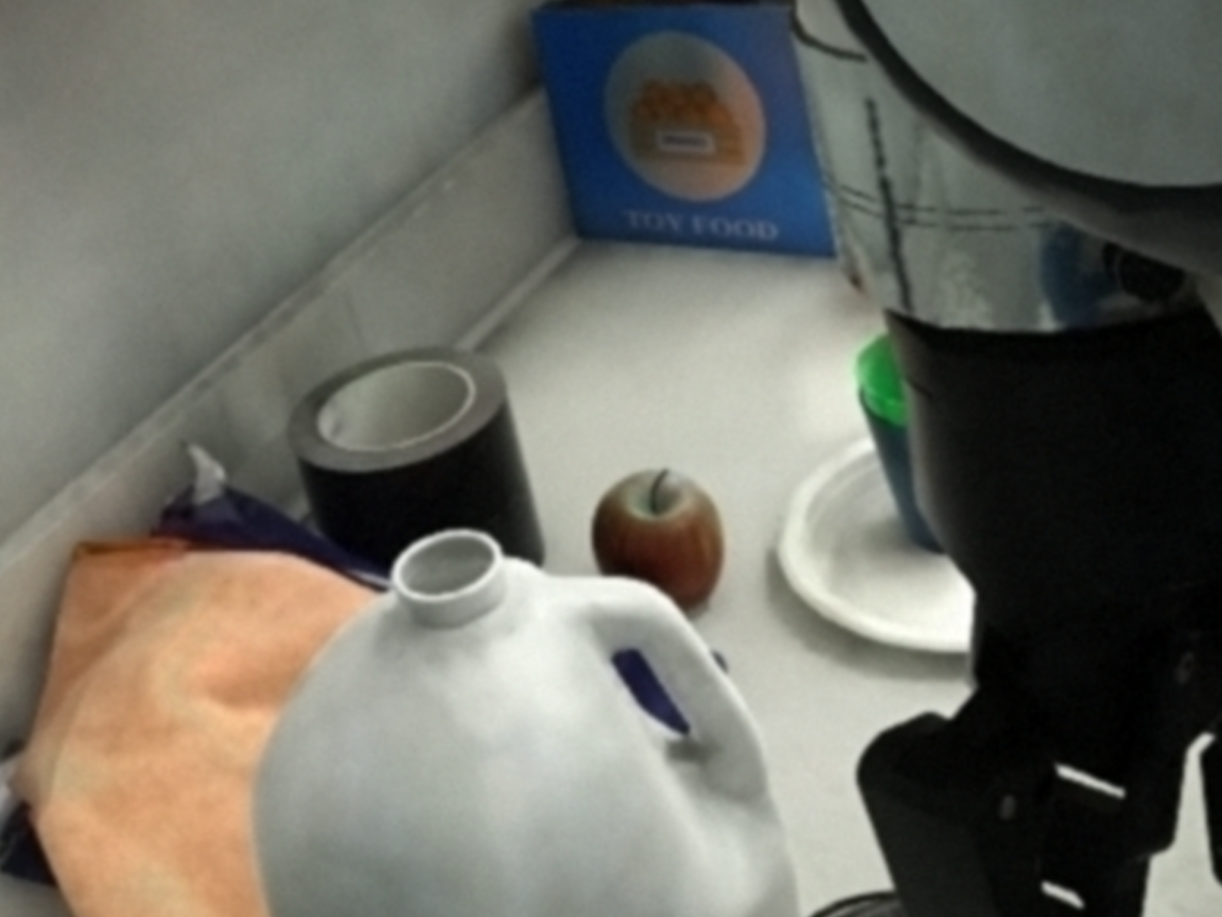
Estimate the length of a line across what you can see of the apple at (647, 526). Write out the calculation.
Actual size ≈ 6.6 cm
Edge pixels: (598, 503), (724, 563)
Apparent size = √((724 − 598)² + (563 − 503)²) = 140 px
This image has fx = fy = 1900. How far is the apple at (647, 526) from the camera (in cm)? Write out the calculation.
Distance = focal length × actual size / apparent size = 1900 × 6.6 / 140 = 89.6 cm
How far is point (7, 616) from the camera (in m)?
0.898
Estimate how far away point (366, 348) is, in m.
1.111
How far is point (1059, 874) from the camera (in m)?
0.359
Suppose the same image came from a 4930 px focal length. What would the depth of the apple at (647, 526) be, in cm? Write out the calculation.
Distance = focal length × actual size / apparent size = 4930 × 6.6 / 140 = 232.4 cm
